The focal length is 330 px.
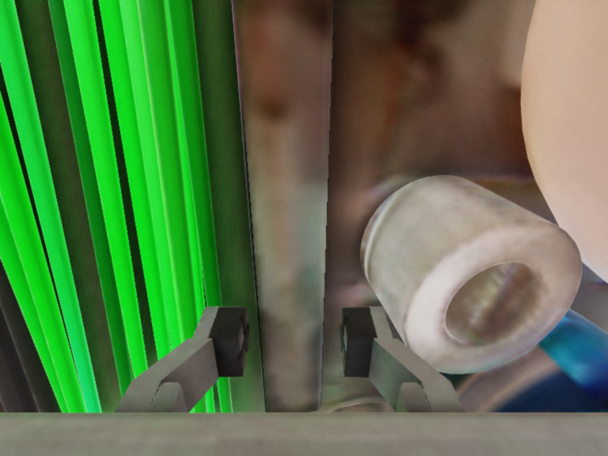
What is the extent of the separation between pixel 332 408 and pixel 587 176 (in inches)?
6.68

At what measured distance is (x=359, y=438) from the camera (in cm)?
6.7

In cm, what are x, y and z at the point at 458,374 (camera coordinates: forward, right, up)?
(15.1, 7.0, -6.6)

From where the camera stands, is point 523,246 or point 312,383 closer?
point 523,246

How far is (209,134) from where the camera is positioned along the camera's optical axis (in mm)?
116

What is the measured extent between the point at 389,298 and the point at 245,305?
6.7 centimetres

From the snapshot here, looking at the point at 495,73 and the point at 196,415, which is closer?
the point at 196,415

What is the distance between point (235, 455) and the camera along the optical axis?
2.52 inches

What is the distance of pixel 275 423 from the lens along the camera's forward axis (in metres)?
0.071

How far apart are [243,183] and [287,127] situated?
0.036 meters

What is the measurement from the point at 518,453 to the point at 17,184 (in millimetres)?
134

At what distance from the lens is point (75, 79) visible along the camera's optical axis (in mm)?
97

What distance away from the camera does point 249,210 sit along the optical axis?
108mm

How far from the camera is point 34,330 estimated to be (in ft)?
0.365

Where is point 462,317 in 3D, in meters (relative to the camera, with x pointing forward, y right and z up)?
(0.131, 0.062, -0.035)

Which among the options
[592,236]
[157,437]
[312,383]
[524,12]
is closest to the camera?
[157,437]

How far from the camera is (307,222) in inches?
4.43
